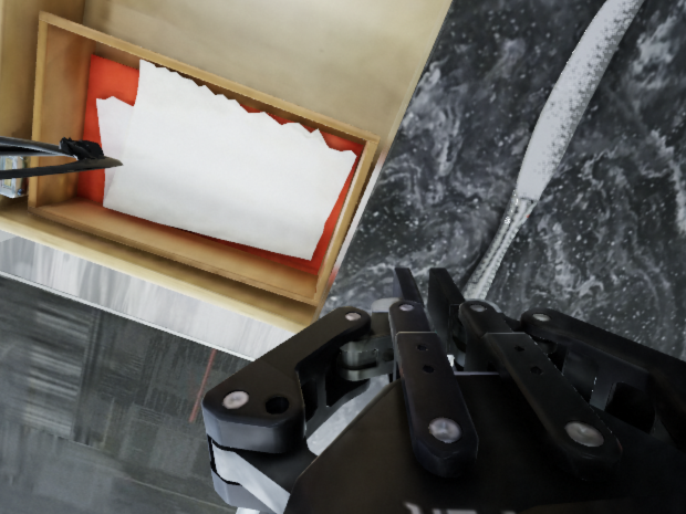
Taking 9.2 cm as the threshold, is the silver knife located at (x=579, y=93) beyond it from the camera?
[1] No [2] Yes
[2]
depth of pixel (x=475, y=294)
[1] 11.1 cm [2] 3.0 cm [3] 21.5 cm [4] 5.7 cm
[3]
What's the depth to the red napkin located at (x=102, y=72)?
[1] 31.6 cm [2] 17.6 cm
[1]
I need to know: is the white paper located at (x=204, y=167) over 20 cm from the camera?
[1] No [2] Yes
[2]
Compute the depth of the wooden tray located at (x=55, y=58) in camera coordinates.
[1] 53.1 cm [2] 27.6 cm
[2]
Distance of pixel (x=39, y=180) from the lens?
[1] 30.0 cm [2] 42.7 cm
[1]
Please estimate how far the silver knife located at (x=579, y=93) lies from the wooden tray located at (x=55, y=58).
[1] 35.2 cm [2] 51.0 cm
[1]
